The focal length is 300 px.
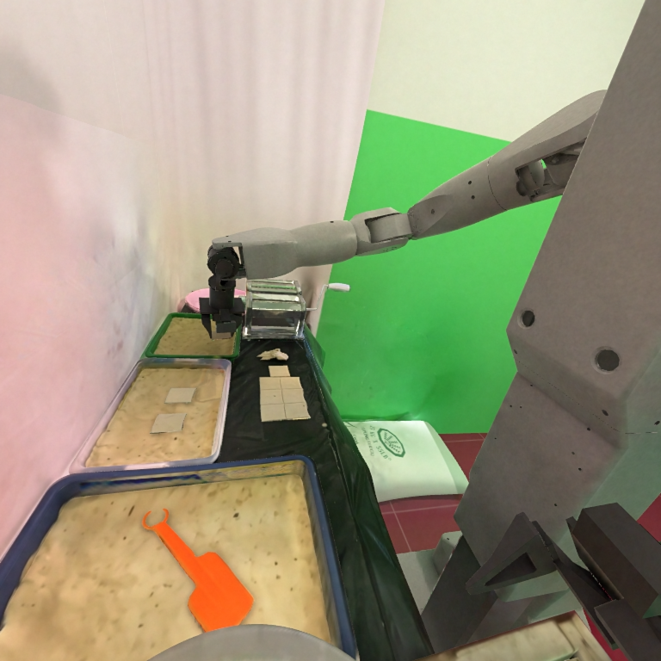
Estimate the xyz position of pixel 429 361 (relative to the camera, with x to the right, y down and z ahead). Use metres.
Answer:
(0.553, 0.171, 1.708)

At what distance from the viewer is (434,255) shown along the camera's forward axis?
143.7 cm

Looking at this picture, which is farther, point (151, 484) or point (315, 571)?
point (151, 484)

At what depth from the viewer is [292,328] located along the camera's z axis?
3.496ft

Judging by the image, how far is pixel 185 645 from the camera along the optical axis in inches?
8.92

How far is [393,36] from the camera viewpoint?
1056mm

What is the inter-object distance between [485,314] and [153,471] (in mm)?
1644

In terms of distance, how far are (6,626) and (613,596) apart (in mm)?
544

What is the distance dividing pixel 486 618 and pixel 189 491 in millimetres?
660

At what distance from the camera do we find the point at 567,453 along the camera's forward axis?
0.447 meters

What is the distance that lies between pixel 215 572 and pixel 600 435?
525 millimetres

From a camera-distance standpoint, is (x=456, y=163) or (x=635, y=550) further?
(x=456, y=163)

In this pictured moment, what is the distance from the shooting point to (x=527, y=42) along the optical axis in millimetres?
1133

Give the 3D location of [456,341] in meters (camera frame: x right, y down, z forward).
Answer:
(0.696, 0.059, 1.682)

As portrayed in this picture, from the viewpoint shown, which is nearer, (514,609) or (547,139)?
(547,139)

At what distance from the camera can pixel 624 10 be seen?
114.4 cm

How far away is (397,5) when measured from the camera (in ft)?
3.352
